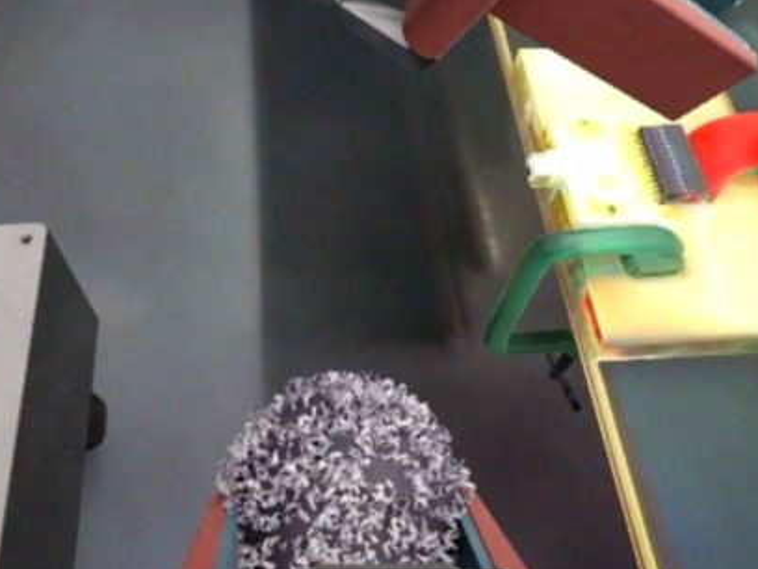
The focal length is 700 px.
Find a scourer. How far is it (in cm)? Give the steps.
Location: (366, 502)
Endpoints: (237, 554), (444, 427)
Span in the image = √((444 − 237)² + (554 − 427)²) = 243 px
Actual span ≈ 6.8 cm
Depth = focal length × actual span / span in the image = 700 × 6.8 / 243 = 19.6 cm
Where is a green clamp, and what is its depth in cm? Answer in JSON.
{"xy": [660, 248], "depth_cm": 23.2}
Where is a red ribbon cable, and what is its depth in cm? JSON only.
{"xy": [727, 153], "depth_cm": 25.8}
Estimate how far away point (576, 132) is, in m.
0.267
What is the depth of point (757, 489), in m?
0.216
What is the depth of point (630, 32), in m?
0.144
